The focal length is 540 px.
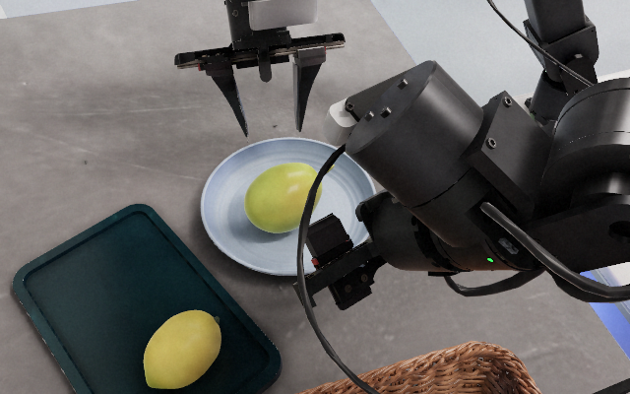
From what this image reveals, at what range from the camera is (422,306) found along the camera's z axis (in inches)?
21.67

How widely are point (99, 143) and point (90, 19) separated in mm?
297

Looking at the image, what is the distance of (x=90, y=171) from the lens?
659 millimetres

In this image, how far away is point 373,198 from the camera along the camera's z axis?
350 mm

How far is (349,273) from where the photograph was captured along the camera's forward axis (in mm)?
356

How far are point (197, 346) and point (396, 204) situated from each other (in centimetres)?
23.3

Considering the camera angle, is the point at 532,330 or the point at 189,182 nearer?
the point at 532,330

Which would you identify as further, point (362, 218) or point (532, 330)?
point (532, 330)

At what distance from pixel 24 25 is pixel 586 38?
81.6 centimetres

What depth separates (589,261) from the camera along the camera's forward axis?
0.23 m

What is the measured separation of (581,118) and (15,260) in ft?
1.86

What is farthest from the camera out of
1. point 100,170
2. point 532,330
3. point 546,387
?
point 100,170

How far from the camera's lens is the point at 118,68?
79.0 centimetres

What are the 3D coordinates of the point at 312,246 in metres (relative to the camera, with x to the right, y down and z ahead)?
(-0.002, 0.033, 0.353)

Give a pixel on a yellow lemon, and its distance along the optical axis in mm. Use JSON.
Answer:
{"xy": [179, 361], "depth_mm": 451}

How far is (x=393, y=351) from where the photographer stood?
519 millimetres

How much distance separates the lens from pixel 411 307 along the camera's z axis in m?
0.55

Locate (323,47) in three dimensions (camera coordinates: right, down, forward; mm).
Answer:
(8, -148, 532)
